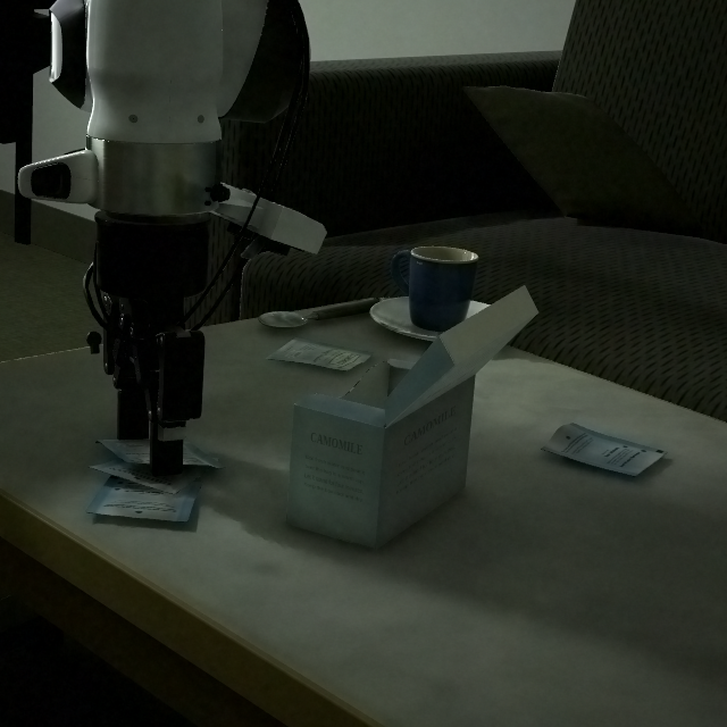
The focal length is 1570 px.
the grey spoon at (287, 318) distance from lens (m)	1.449
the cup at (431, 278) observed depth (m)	1.416
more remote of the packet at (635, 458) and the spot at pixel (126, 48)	packet at (635, 458)
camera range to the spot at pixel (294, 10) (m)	1.083
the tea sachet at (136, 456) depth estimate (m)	1.080
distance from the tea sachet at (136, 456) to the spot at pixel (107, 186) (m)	0.190
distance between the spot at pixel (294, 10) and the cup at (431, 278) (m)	0.388
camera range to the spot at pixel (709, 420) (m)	1.273
